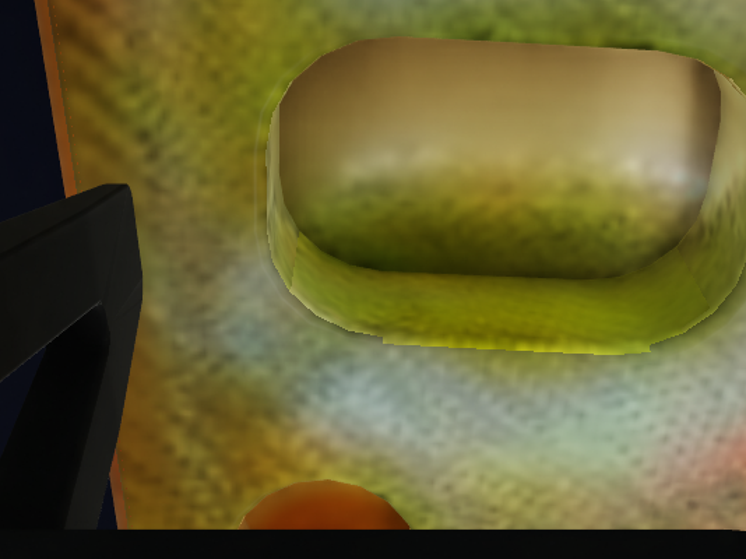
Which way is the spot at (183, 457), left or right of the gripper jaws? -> Left.
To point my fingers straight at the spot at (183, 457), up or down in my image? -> Down.
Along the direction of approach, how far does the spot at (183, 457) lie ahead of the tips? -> 55 millimeters.
